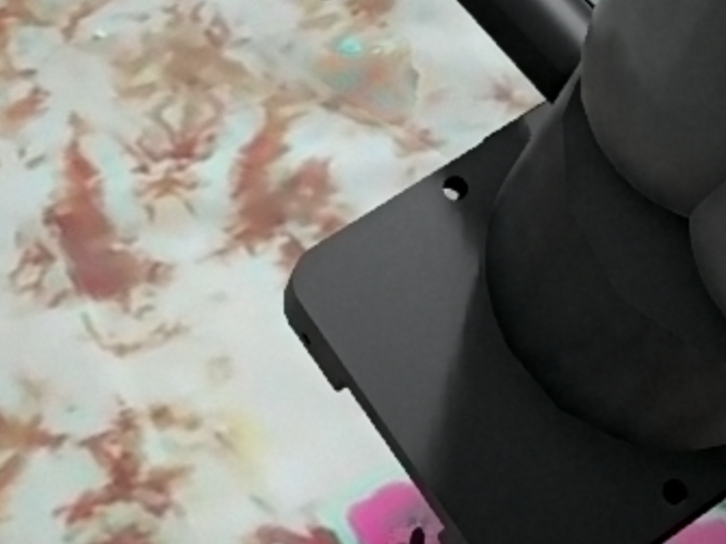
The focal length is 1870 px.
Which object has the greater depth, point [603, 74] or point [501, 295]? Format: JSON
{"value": "point [501, 295]"}

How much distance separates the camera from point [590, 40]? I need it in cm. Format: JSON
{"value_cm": 24.1}

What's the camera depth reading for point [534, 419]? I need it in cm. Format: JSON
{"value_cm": 28.1}

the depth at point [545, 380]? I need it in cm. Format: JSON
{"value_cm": 27.9}

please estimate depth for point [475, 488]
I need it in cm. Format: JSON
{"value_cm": 27.6}

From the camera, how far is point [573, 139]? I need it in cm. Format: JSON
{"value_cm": 24.6}

